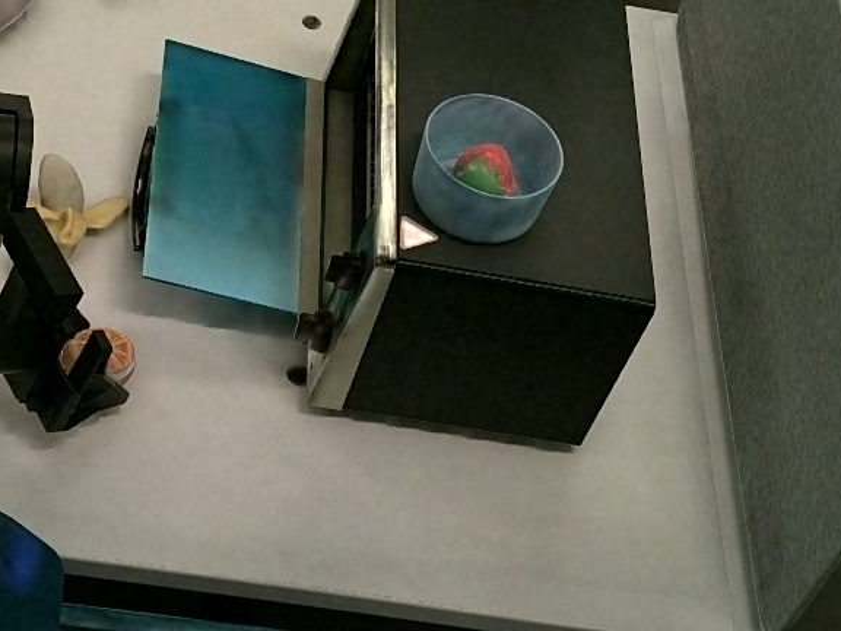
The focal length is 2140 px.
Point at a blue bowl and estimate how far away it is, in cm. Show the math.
Position in the image: (454, 120)
Endpoints: (450, 233), (516, 102)
Size in the image = √((516 - 450)² + (233 - 102)²) = 147 px
Real size ≈ 12.2 cm
Distance from the camera = focal length × real size / size in the image = 2140 × 12.2 / 147 = 177.6 cm
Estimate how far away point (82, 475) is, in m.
1.716
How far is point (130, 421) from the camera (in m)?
1.760
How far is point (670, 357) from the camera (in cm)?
193.2
